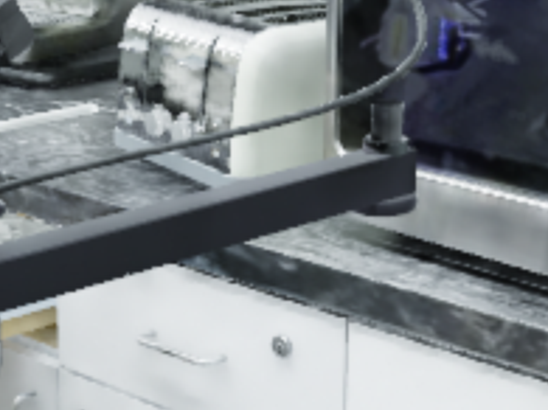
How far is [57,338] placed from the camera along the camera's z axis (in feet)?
6.393

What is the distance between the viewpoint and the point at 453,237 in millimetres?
1534

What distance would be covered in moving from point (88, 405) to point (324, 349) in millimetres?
370

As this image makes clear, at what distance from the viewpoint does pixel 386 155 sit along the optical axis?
3.078ft

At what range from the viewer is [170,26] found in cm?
185.3

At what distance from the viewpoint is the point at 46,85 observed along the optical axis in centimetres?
227.9

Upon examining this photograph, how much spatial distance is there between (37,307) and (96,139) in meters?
0.245

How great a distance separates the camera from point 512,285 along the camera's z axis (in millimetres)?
1520

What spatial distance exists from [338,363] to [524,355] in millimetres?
219

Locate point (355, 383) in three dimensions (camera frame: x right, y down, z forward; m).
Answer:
(0.074, 0.163, 1.580)

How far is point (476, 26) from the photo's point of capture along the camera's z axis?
1477 millimetres

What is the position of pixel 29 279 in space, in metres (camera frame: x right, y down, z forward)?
(-0.111, 0.034, 0.784)

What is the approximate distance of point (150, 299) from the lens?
1.757 m

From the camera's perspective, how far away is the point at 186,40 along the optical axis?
71.58 inches

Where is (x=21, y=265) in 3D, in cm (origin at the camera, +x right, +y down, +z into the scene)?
(-11.4, 2.7, 78.0)

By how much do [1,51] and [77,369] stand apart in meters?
0.358
